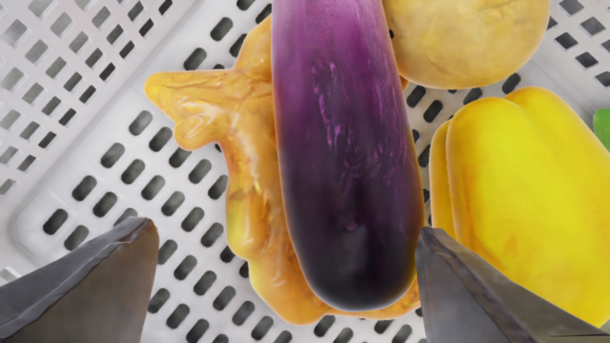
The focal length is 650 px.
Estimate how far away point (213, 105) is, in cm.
22.3
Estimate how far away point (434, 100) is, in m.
0.27
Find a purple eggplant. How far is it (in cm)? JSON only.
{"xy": [364, 137], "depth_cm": 19.1}
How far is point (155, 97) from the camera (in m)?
0.22
